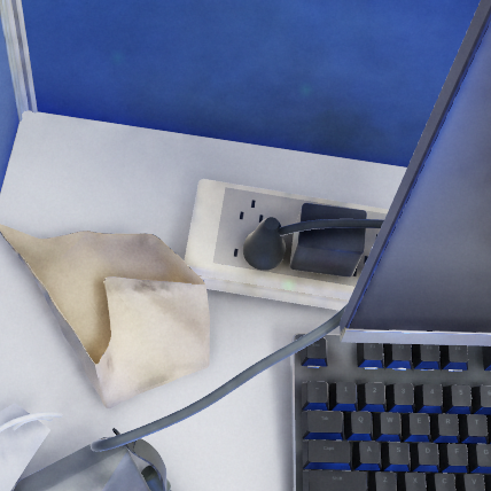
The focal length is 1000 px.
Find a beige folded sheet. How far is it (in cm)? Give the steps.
Location: (133, 294)
Endpoints: (57, 321), (173, 251)
Size in pixels = sqrt((173 - 57)^2 + (321 - 251)^2) = 135 px
Physical size: about 9.2 cm
Distance = focal length * physical size / size in pixels = 1000 * 9.2 / 135 = 68.1 cm
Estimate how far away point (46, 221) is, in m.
0.742
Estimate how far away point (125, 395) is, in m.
0.679
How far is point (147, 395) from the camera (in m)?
0.685
